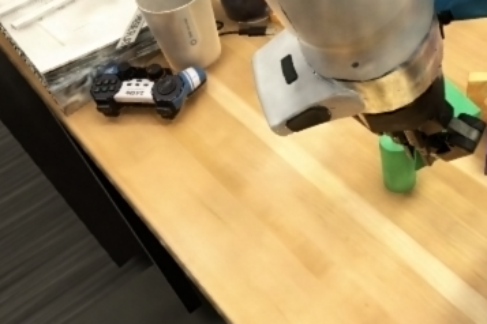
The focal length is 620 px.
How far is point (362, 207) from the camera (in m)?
0.709
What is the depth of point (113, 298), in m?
1.947
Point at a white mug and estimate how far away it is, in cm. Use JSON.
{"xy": [187, 11], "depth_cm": 81.1}
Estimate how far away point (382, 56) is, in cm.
36.1
